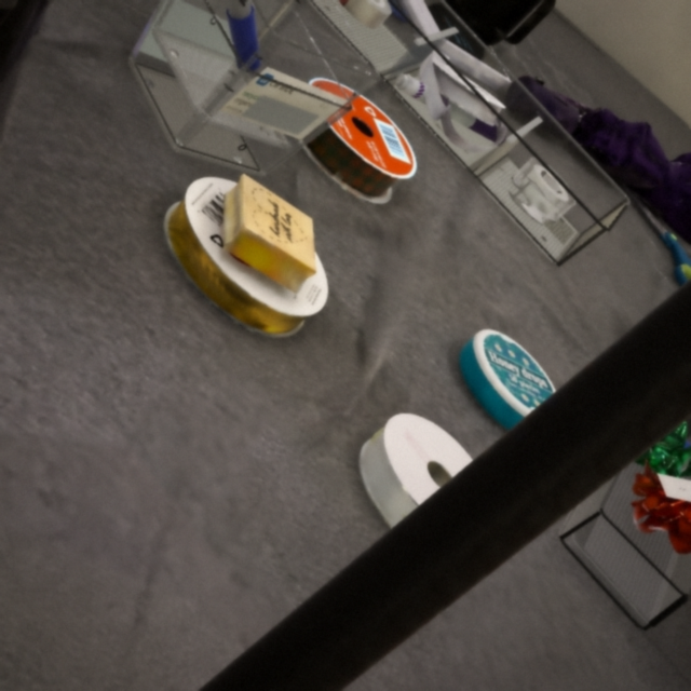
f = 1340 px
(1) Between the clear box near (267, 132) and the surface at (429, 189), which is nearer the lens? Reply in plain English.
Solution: The clear box near (267, 132) is nearer the lens.
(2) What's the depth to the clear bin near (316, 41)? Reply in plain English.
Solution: 84.2 cm or so.
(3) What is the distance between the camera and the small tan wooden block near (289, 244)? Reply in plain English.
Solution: Depth: 71.8 cm.
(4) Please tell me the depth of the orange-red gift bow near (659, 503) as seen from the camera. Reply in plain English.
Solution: It's 86.7 cm away.
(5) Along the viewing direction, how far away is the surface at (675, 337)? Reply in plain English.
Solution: The camera is 28.0 cm from the surface at (675, 337).
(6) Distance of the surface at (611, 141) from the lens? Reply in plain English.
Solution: Approximately 138.3 cm.
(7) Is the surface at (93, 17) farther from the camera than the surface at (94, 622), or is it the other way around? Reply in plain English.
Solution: the surface at (93, 17)
